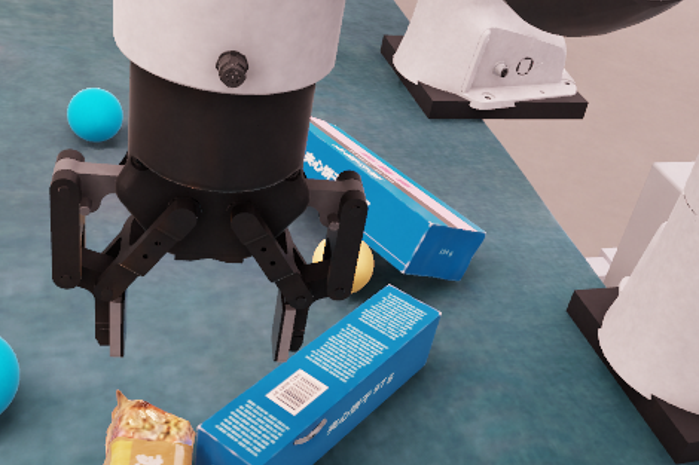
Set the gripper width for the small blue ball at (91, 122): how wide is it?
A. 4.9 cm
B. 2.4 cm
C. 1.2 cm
A
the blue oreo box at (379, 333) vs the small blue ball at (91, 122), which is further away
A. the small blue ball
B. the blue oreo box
A
